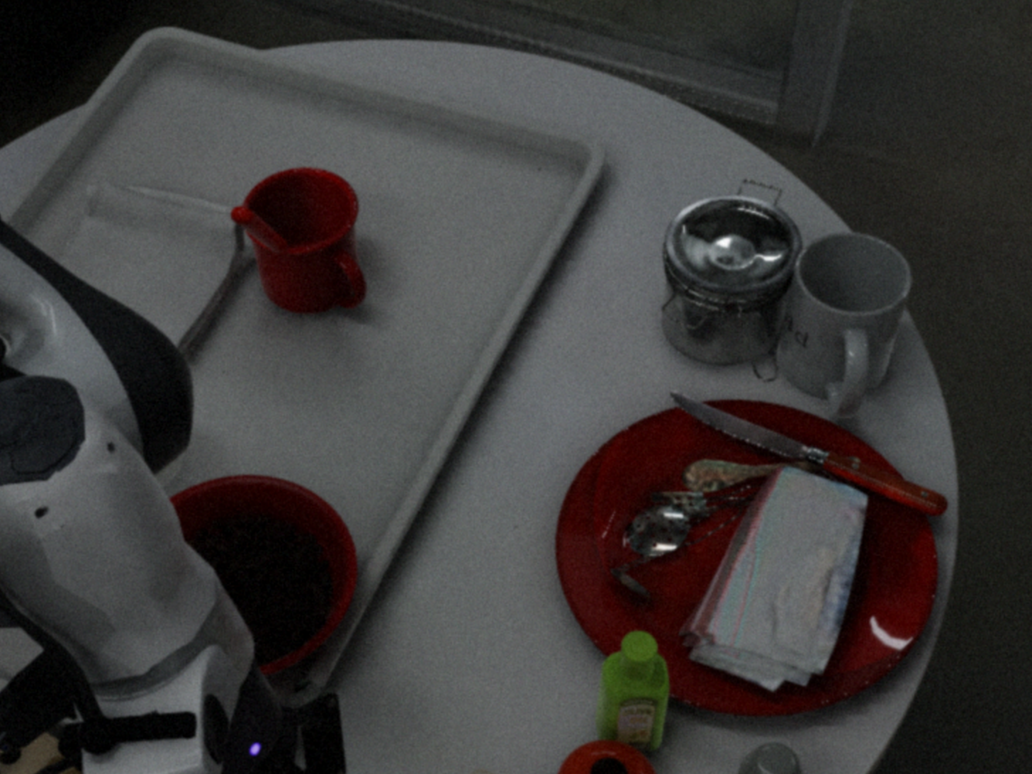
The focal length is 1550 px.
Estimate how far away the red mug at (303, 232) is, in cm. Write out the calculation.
Actual span ≈ 11.3 cm
Opposite edges: (296, 168), (312, 312)
Apparent span = √((312 - 296)² + (312 - 168)²) = 145 px
Distance = focal length · actual span / apparent span = 1550 · 11.3 / 145 = 120.8 cm
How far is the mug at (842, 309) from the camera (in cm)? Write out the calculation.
Actual span ≈ 12.5 cm
Opposite edges: (816, 398), (865, 234)
Apparent span = √((865 - 816)² + (398 - 234)²) = 171 px
Distance = focal length · actual span / apparent span = 1550 · 12.5 / 171 = 113.3 cm
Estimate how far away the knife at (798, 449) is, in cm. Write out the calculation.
Actual span ≈ 20.7 cm
Opposite edges: (672, 399), (946, 509)
Apparent span = √((946 - 672)² + (509 - 399)²) = 295 px
Distance = focal length · actual span / apparent span = 1550 · 20.7 / 295 = 108.8 cm
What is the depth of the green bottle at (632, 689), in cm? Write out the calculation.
Actual span ≈ 4.3 cm
Opposite edges: (599, 685), (668, 694)
Apparent span = √((668 - 599)² + (694 - 685)²) = 70 px
Distance = focal length · actual span / apparent span = 1550 · 4.3 / 70 = 95.2 cm
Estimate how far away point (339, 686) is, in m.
1.058
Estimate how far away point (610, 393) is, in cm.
118.4
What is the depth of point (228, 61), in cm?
140.3
